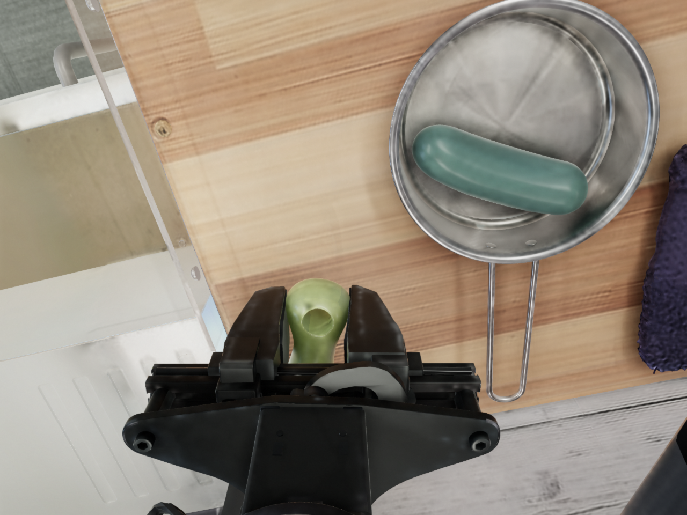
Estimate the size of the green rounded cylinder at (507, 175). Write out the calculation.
Actual span ≈ 7.2 cm
Edges: (412, 146), (585, 199)
Span in the image = √((585 − 412)² + (199 − 146)²) = 181 px
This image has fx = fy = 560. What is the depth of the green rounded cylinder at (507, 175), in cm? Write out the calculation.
Depth = focal length × actual span / span in the image = 560 × 7.2 / 181 = 22.3 cm
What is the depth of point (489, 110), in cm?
23.1
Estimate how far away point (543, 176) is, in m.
0.219
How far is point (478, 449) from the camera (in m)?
0.152
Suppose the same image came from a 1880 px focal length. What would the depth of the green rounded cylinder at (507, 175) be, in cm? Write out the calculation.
Depth = focal length × actual span / span in the image = 1880 × 7.2 / 181 = 74.8 cm
